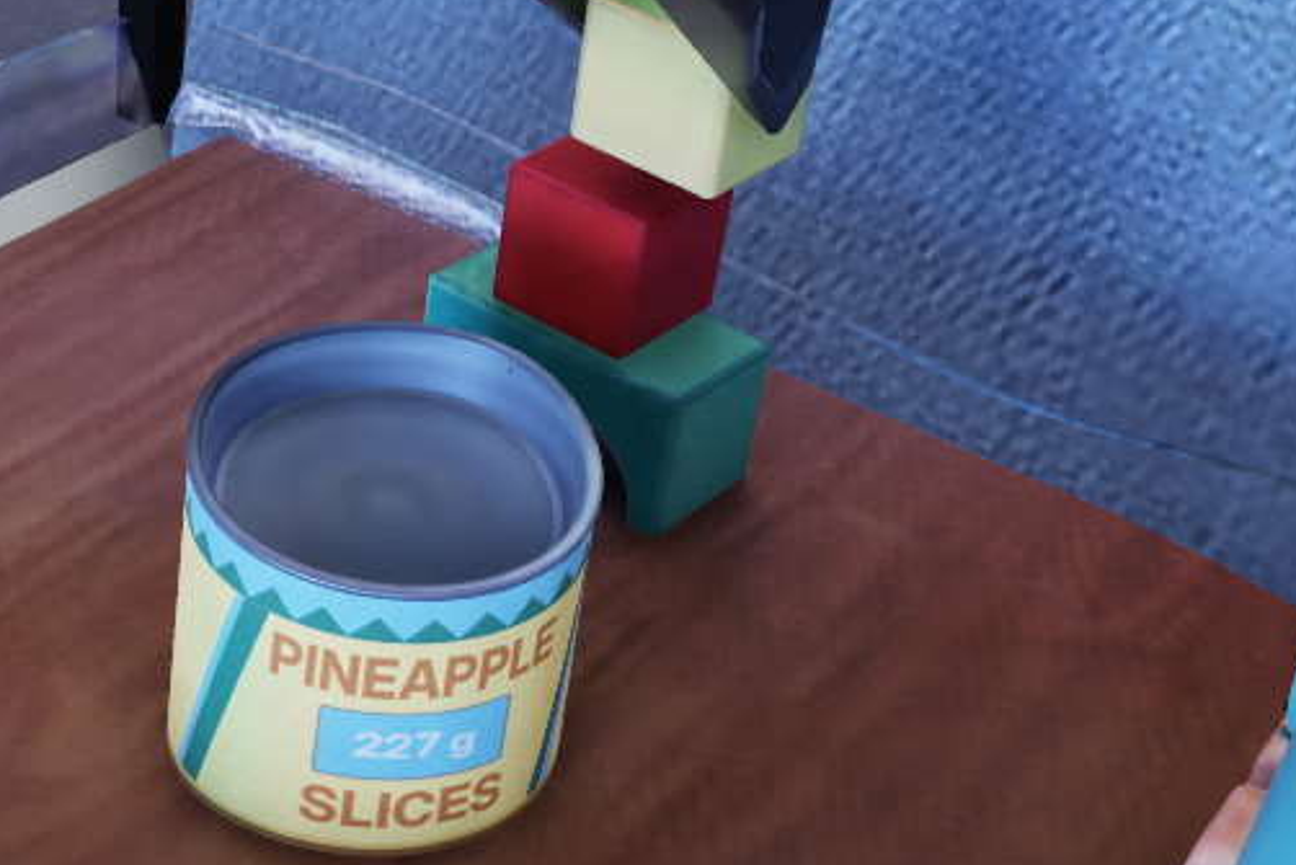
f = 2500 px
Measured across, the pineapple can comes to 0.061 m.
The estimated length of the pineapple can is 0.087 m.
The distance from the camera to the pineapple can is 0.362 m.
